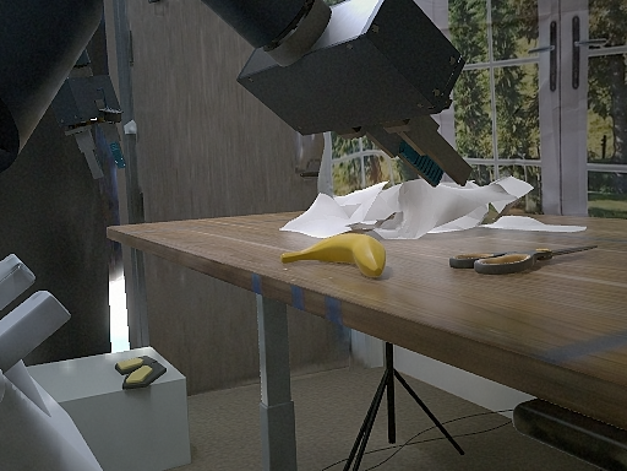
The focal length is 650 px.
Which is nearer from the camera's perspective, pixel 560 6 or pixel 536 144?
pixel 560 6

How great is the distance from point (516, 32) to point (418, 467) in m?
1.420

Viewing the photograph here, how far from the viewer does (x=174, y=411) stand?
2.160 m

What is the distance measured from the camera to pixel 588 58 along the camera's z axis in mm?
1160

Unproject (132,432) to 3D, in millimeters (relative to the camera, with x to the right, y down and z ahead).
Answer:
(-585, 637, 2100)

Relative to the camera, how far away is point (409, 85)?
1.297 ft

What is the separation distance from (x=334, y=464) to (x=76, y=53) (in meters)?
2.026

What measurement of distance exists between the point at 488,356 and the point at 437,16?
1183mm

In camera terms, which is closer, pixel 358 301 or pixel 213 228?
pixel 358 301

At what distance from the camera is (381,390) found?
6.458 feet

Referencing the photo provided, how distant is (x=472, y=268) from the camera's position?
0.681m

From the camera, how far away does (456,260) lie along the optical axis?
0.687 meters

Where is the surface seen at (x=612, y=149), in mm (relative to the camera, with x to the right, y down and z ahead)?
(532, -153, 1151)

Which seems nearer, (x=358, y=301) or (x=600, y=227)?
(x=358, y=301)

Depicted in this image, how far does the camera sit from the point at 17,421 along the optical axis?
0.591m

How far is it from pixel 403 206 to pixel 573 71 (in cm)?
46.1

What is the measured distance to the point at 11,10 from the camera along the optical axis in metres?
0.270
